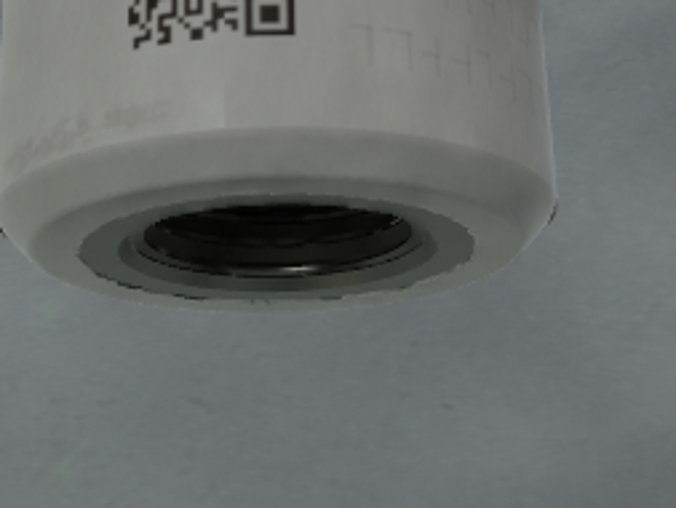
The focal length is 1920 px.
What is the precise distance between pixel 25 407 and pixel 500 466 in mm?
82

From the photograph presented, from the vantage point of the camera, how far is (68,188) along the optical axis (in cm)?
12.3

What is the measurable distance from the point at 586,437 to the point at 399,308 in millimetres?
51

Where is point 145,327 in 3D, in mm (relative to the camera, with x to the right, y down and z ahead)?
(-34, 13, 344)

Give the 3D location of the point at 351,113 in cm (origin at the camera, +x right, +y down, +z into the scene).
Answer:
(0.1, -0.9, 11.8)

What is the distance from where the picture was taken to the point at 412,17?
122 mm

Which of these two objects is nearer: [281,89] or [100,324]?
[281,89]

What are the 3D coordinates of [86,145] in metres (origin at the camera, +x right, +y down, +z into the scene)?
(-0.016, -0.007, 0.121)

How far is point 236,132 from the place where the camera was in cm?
11.8

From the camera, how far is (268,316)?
34.3 cm

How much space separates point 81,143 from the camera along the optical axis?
0.121 meters

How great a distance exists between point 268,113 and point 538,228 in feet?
0.087

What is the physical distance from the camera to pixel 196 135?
11.8 cm

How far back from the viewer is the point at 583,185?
0.374 m

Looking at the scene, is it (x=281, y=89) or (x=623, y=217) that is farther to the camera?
(x=623, y=217)

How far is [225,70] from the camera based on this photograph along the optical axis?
0.118 metres

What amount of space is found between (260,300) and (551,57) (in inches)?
11.24

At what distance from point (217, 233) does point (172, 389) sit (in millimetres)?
183

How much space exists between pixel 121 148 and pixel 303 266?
0.029 m

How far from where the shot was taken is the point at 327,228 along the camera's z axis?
0.478 feet
